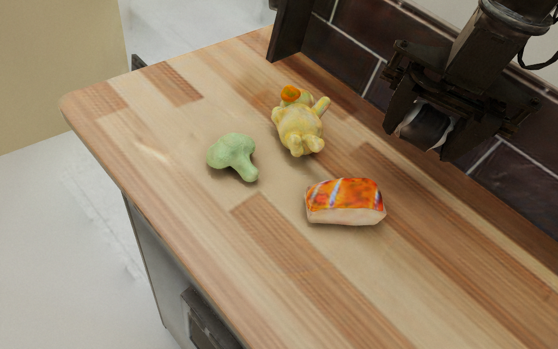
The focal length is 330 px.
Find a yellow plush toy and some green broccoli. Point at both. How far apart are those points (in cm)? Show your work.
Yellow plush toy: pixel (301, 122), depth ≈ 26.6 cm
Green broccoli: pixel (237, 154), depth ≈ 24.8 cm
Difference across the image ≈ 5.5 cm
Depth difference = 26.6 − 24.8 = 1.8 cm
Distance = √(difference across the image² + depth difference²) = √(5.5² + 1.8²) = 5.8 cm
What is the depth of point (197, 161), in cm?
26.2
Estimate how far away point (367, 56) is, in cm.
32.8
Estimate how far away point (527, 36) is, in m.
0.184
